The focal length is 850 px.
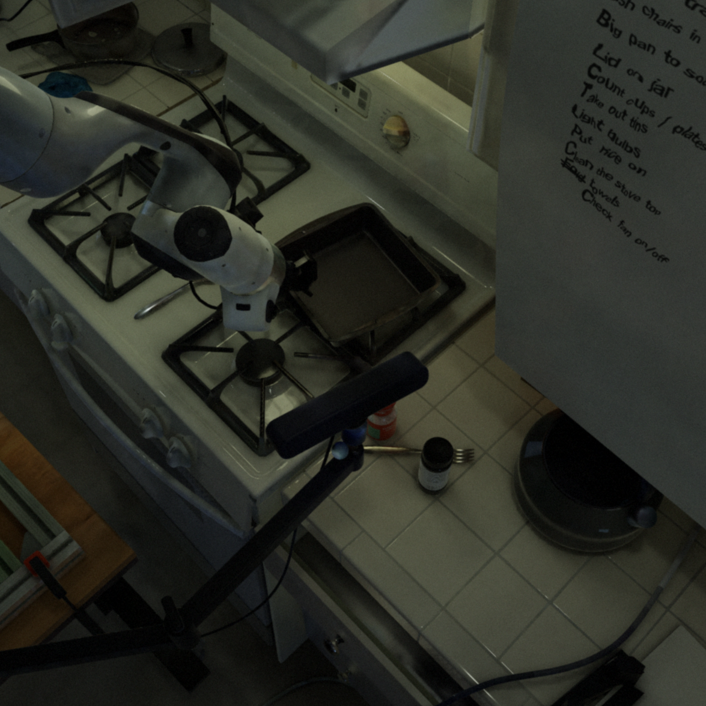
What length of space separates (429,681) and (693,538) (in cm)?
41.9

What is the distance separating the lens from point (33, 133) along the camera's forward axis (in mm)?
860

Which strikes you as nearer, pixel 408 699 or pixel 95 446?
pixel 408 699

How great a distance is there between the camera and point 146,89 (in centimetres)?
170.7

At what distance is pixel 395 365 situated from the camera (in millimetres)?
852

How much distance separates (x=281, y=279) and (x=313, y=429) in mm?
404

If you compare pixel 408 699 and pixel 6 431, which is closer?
pixel 408 699

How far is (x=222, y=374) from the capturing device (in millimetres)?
1383

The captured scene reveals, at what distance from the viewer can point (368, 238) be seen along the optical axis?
1467 mm

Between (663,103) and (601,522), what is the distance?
60.1 cm

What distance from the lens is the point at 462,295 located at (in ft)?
4.716

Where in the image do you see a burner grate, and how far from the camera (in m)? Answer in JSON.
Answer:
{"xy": [180, 347], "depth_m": 1.344}

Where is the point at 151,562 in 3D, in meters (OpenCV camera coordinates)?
(-0.504, 0.524, 2.121)

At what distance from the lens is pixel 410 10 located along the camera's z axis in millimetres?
785

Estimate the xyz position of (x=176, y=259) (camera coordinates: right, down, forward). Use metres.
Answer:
(-0.224, -0.118, 1.076)

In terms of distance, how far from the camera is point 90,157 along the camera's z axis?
92.9cm

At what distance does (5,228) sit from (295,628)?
3.324 ft

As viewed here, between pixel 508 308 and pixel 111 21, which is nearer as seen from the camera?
pixel 508 308
